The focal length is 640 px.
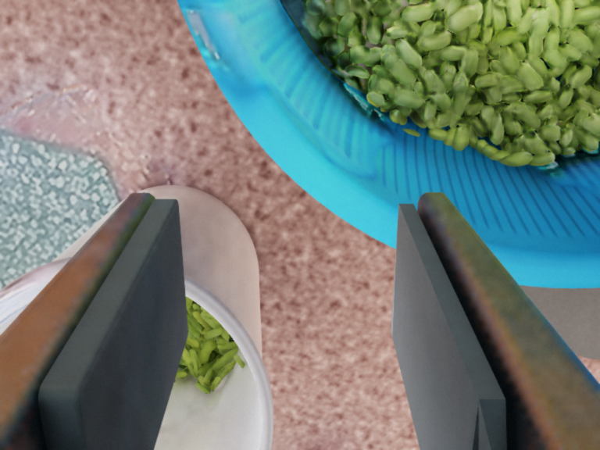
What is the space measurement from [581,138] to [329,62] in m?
0.169

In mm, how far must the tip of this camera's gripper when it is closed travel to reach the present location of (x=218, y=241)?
669

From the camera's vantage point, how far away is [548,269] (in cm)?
33.3

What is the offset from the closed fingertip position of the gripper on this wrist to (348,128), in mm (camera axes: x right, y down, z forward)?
(30, -62, 284)

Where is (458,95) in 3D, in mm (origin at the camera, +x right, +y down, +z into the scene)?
(101, -82, 409)

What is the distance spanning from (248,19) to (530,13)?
0.606ft

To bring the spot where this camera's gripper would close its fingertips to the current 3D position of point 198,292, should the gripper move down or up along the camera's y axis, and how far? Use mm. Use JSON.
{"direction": "down", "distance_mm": 54}

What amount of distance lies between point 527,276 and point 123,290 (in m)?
0.305

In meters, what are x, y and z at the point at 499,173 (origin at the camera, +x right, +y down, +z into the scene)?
(0.126, -0.033, 0.405)

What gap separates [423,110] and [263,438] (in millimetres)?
366

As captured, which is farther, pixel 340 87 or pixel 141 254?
pixel 340 87

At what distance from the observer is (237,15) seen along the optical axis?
1.024 ft

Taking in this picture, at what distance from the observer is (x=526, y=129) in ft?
1.339

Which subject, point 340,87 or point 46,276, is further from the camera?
point 46,276

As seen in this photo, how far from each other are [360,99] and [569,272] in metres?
0.165

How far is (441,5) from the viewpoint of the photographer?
38.5cm

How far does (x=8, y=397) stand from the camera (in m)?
0.046

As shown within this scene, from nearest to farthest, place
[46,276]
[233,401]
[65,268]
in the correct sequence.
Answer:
[65,268] < [46,276] < [233,401]

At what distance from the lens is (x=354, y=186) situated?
32.0 centimetres

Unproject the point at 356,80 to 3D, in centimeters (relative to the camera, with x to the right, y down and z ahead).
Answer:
(3.6, -9.2, 41.0)

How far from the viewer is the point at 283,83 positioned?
336 mm

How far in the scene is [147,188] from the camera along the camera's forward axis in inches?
35.57

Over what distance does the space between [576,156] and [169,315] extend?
1.283 ft

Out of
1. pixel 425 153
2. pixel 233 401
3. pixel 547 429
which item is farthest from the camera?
pixel 233 401

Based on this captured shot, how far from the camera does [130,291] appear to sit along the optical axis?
6.2cm

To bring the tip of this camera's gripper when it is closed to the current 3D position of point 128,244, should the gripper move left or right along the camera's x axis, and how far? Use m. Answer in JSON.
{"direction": "left", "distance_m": 0.018}

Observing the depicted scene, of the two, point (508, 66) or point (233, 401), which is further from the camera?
point (233, 401)
